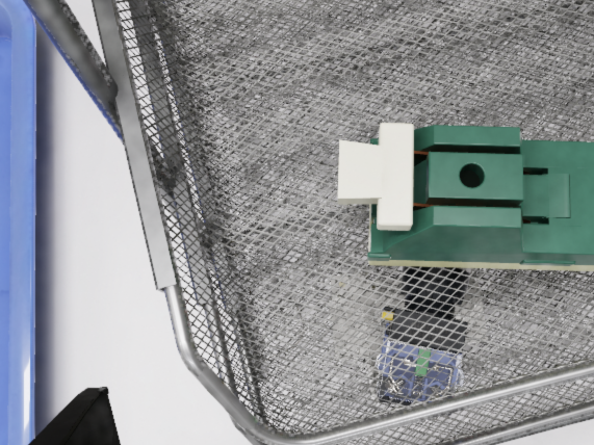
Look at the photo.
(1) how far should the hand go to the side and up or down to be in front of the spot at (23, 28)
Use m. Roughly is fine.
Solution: Roughly 0.20 m to the left and 0.02 m up.
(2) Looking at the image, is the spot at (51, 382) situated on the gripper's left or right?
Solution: Hmm, left.
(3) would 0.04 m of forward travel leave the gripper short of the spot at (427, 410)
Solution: Yep.
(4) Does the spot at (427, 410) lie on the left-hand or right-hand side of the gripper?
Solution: Right, judging by the image.
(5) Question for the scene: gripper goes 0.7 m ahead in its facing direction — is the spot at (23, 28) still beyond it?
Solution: Nope.
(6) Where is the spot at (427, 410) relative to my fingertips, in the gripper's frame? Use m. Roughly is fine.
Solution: The TCP reaches the spot at (427, 410) after a tool-frame translation of 0.02 m to the right, 0.07 m down and 0.08 m forward.
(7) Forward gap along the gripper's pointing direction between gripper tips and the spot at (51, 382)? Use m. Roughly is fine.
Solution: About 0.21 m along the axis.
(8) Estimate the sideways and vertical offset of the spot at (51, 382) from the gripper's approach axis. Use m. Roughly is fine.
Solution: In the tool frame, pointing the fingers straight at the spot at (51, 382) calls for a shift of 0.18 m to the left and 0.16 m down.
